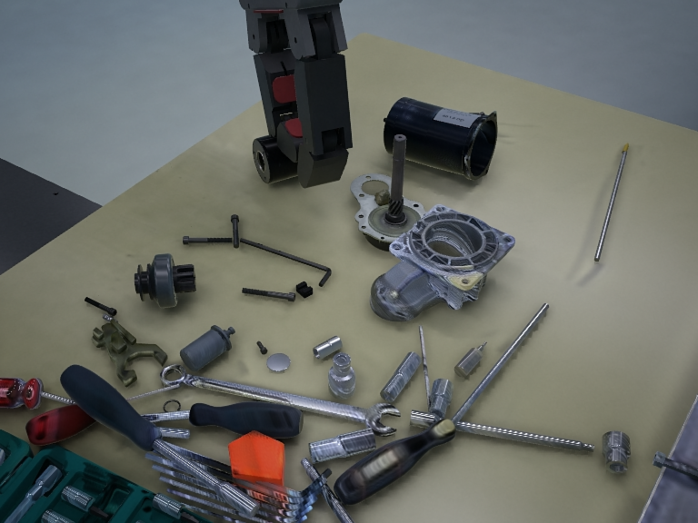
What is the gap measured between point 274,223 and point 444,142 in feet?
0.671

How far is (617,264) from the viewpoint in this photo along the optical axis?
0.791 m

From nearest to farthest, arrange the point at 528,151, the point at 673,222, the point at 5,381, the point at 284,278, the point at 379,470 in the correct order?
the point at 379,470, the point at 5,381, the point at 284,278, the point at 673,222, the point at 528,151

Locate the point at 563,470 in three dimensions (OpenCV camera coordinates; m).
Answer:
(0.164, 0.161, 0.608)

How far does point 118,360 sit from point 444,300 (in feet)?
0.978

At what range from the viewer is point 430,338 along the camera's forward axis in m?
0.712

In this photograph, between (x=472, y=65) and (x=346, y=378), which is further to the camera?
(x=472, y=65)

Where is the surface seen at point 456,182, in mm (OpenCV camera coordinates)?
(121, -89, 894)

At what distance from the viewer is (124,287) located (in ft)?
2.486

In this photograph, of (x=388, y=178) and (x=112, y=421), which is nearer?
(x=112, y=421)

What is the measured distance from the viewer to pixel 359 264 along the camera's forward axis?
0.787 meters

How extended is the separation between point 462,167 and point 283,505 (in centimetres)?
43.6

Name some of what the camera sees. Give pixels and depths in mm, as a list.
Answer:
- grey cast housing (455, 274): 706 mm
- silver combination wrench (371, 421): 634 mm
- clear red screwdriver (31, 396): 630 mm
- long silver socket (400, 381): 657 mm

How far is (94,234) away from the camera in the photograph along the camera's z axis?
817 millimetres

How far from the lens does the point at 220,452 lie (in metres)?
0.617

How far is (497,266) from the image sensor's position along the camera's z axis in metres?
0.787

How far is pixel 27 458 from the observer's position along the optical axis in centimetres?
58.0

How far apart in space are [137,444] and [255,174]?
395 mm
